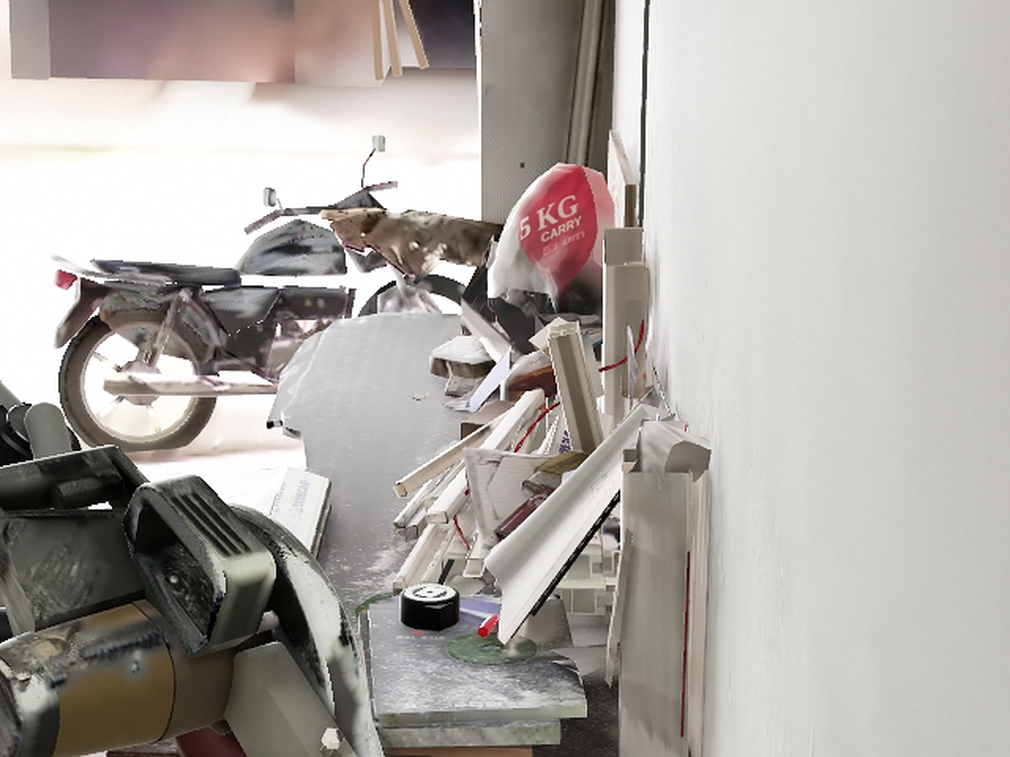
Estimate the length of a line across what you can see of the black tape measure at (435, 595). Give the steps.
Real span ≈ 5.9 cm
Edge pixels: (399, 602), (458, 592)
Span in pixels = √((458 − 399)² + (602 − 592)²) = 60 px
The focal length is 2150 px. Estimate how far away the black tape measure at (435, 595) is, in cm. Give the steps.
Distance = focal length × real span / span in pixels = 2150 × 5.9 / 60 = 211.4 cm
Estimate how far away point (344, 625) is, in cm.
153.2
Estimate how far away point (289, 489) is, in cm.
256.8
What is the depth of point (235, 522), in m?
1.509
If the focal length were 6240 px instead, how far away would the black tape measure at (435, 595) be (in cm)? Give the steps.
Distance = focal length × real span / span in pixels = 6240 × 5.9 / 60 = 613.6 cm
